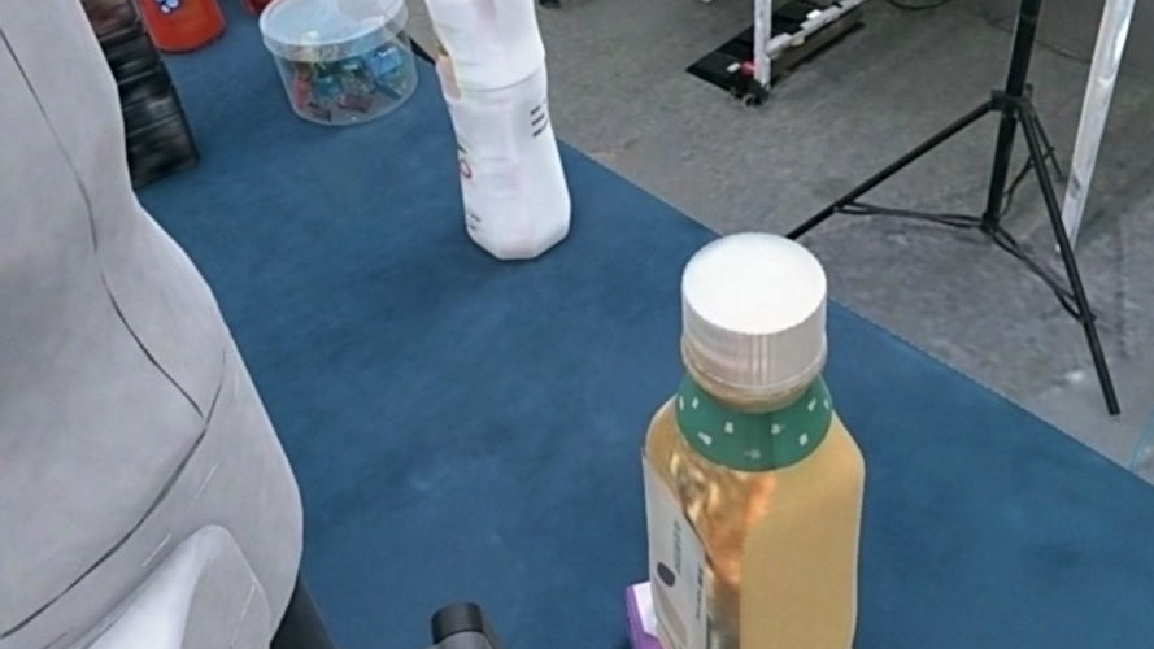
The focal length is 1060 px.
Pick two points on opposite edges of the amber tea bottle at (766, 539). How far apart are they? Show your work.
Physical span ≈ 7.2 cm
Edge pixels: (649, 536), (857, 542)
Apparent span = √((857 - 649)² + (542 - 536)²) = 208 px
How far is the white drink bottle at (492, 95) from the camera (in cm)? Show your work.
Physical span ≈ 5.5 cm
Edge pixels: (447, 104), (546, 86)
Apparent span = √((546 - 447)² + (104 - 86)²) = 101 px
Depth = focal length × physical span / apparent span = 1060 × 5.5 / 101 = 57.7 cm
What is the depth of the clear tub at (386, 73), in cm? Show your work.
Physical span ≈ 9.2 cm
Edge pixels: (288, 94), (415, 64)
Apparent span = √((415 - 288)² + (94 - 64)²) = 130 px
Depth = focal length × physical span / apparent span = 1060 × 9.2 / 130 = 75.0 cm
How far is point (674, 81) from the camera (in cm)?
209.1
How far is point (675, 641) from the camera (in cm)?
38.5
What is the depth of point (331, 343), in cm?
60.2
